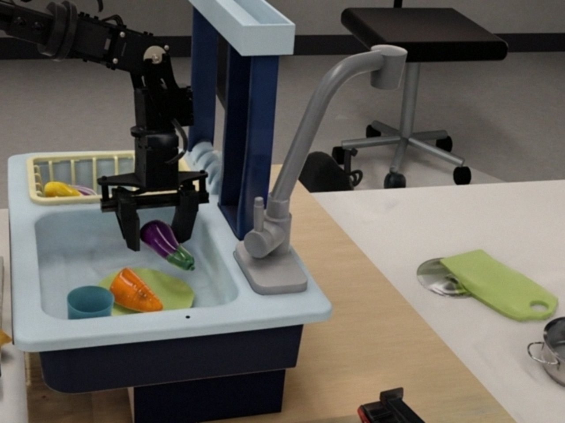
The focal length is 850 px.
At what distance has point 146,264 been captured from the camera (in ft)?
2.68

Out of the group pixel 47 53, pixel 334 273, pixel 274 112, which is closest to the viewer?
pixel 47 53

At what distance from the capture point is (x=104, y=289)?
2.256 feet

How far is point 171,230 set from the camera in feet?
2.52

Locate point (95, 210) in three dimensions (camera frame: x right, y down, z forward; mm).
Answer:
(-177, -1, 808)

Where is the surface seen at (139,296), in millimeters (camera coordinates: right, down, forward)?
(-122, 73, 727)

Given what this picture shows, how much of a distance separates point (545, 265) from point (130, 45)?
61.3cm

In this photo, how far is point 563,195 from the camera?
48.79 inches

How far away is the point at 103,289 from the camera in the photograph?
68.8 cm

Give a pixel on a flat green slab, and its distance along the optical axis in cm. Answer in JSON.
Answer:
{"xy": [484, 276], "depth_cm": 101.2}

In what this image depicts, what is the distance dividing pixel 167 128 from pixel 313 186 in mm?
1984

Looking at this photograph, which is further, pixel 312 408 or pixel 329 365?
pixel 329 365

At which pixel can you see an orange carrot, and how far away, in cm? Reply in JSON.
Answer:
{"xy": [140, 294], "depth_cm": 72.8}

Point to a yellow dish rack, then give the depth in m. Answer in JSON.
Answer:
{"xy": [115, 155], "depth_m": 0.910}

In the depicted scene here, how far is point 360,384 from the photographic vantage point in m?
0.81

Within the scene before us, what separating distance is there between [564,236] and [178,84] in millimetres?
618

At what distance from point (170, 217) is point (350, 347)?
0.738ft

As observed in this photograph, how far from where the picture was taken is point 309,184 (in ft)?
8.90

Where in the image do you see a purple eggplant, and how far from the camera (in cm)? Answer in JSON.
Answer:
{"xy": [163, 242], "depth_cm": 75.4}

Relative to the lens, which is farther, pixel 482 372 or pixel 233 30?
pixel 482 372

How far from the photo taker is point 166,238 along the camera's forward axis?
0.76 meters
